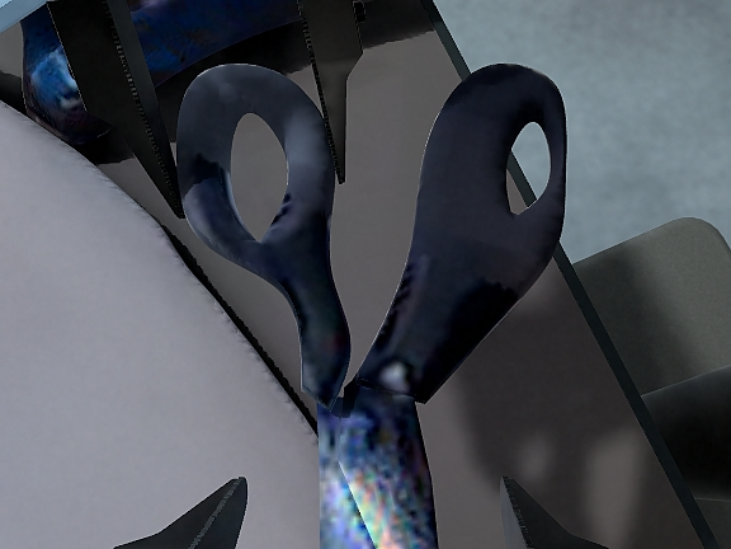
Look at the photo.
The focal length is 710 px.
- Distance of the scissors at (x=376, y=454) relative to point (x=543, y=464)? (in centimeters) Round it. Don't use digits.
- fifteen centimetres
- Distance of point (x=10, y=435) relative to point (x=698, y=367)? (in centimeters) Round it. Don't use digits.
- ninety-seven centimetres
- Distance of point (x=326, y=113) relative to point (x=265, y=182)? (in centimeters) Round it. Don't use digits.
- sixteen centimetres
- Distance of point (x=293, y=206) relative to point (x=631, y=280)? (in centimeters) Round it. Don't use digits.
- ninety-seven centimetres
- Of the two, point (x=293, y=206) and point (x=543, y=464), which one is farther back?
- point (x=543, y=464)
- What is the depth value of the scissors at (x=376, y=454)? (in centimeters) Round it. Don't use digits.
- eighteen centimetres
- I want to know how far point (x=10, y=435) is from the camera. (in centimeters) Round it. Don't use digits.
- thirty centimetres
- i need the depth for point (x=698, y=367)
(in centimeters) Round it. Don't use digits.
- one hundred two centimetres
